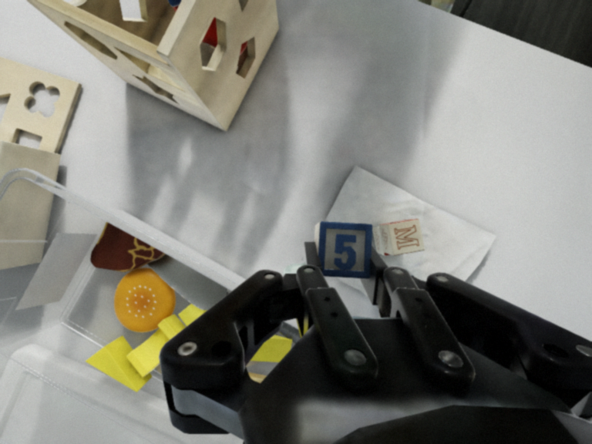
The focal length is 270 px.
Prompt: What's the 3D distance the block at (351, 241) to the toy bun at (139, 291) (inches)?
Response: 10.4

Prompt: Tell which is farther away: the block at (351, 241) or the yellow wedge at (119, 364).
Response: yellow wedge

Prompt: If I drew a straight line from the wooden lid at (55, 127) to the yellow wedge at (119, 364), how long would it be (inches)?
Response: 11.3

